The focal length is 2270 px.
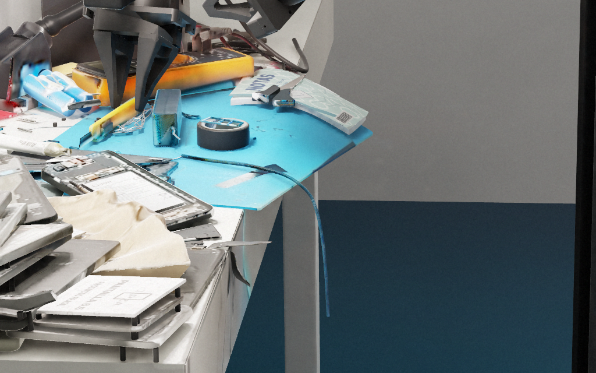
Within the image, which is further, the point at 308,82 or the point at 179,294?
the point at 308,82

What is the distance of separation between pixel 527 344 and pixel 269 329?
17.33 inches

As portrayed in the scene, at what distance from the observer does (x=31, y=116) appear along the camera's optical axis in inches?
91.63

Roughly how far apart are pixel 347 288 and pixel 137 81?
1834 mm

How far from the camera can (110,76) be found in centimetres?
228.4

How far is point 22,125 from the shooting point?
90.38 inches

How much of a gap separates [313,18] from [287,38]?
0.338ft

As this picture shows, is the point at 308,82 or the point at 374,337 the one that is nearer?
the point at 308,82

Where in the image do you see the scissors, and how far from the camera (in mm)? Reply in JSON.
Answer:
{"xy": [281, 96], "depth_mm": 2326}

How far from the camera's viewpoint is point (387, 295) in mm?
4032

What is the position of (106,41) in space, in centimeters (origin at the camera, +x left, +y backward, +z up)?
(19.2, -227.7, 14.5)

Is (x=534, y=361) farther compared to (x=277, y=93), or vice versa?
(x=534, y=361)

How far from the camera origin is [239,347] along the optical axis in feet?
12.46

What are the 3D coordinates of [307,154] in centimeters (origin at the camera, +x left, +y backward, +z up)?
(-0.9, -221.8, 3.2)

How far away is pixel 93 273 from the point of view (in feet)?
5.88

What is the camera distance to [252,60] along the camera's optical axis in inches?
94.99

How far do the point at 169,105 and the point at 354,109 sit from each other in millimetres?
262

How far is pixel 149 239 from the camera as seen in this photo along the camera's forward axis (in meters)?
1.85
